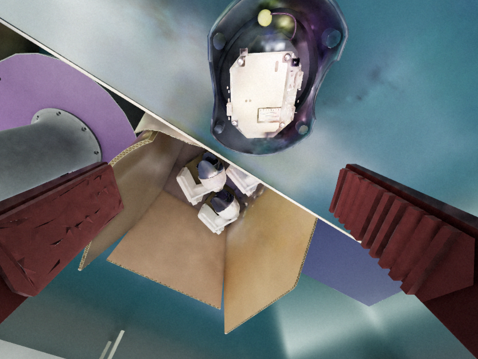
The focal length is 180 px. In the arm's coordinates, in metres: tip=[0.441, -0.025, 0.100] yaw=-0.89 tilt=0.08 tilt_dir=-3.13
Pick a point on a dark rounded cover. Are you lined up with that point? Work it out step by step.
Dark rounded cover: at (265, 48)
Going straight down, the gripper lands at: (233, 135)
Offset right in the image ~ 0.022 m
Offset up in the image ~ 0.064 m
Image right, in the arm's axes = (cos(yaw), sin(yaw)) = (cos(-0.89), sin(-0.89)) = (0.629, -0.777)
Image up, in the arm's axes = (-sin(yaw), cos(yaw)) = (0.777, 0.629)
Move = offset right * image right + offset up * image up = 0.022 * (0.629, -0.777) + 0.064 * (0.777, 0.629) = (0.064, 0.023) m
Target = tip + move = (0.441, -0.025) + (0.064, 0.023) = (0.505, -0.002) m
Distance to move = sqrt(0.064**2 + 0.023**2) = 0.068 m
Lined up (within 0.02 m)? 0.068 >= 0.02, so no
